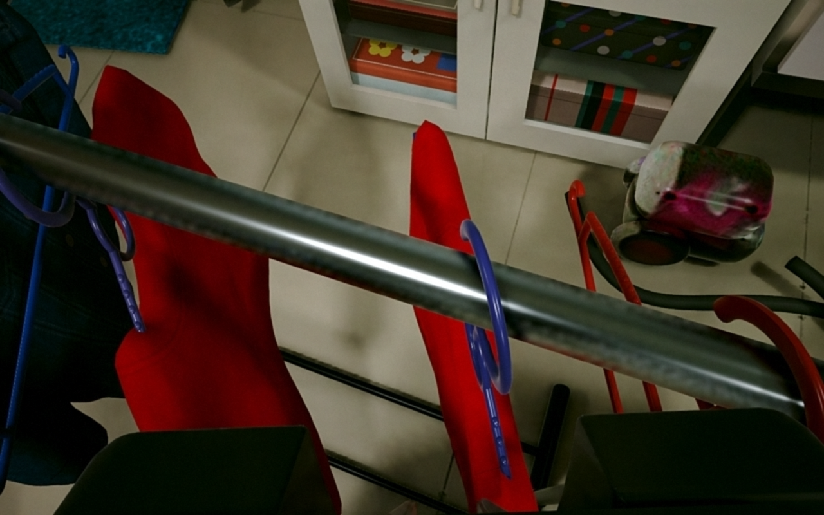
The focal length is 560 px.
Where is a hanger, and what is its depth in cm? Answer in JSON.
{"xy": [802, 359], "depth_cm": 15.5}
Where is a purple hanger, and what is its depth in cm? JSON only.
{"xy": [5, 185], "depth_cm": 22.0}
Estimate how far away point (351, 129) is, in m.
1.384
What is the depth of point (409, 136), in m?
1.363
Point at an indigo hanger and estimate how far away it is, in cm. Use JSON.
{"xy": [474, 340], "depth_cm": 24.7}
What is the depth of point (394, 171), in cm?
132.7
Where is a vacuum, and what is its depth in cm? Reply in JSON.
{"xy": [681, 214], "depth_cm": 102.0}
